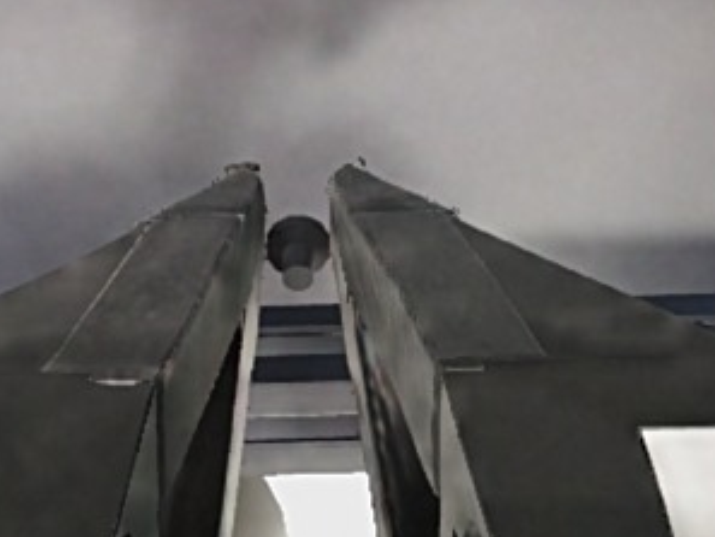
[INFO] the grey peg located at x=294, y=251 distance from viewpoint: 15.9 cm.
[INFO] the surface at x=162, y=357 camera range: 9.8 cm.
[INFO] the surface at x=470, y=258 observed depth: 12.1 cm.
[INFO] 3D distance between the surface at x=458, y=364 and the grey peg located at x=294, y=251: 6.8 cm.
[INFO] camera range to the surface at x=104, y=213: 19.9 cm.
